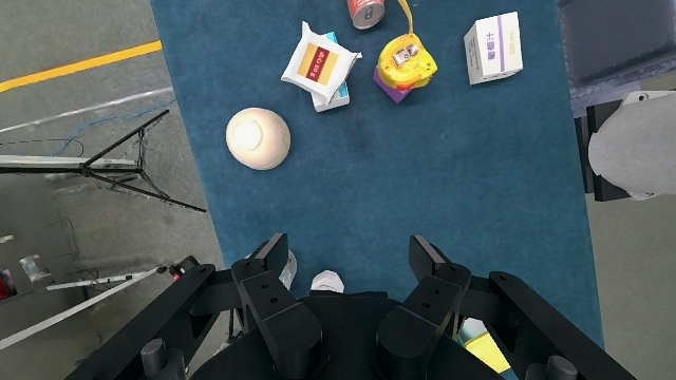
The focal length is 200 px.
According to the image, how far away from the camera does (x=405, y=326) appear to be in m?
0.055

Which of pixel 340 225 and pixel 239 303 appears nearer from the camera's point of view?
pixel 239 303

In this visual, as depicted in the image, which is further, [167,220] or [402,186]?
[167,220]

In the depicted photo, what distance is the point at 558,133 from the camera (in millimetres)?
365

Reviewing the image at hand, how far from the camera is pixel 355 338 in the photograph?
0.061 meters

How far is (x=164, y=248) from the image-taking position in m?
1.221

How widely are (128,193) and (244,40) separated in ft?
4.509

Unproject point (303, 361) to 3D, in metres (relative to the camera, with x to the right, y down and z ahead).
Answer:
(-0.008, 0.041, 0.048)

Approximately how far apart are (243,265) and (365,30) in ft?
1.430

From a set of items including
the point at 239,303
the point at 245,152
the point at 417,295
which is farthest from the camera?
the point at 245,152

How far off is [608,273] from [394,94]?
5.350 ft

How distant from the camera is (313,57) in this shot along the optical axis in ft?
1.039

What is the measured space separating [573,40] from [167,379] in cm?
81.1

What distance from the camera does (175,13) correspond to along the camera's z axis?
0.388 metres

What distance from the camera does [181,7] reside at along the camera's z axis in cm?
38.6

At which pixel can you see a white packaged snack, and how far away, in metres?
(329, 64), 0.315 metres

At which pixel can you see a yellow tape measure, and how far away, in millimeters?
[405, 55], 289 millimeters

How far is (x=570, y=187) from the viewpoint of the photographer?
0.372 metres

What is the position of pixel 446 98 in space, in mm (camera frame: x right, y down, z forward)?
(198, -167, 372)
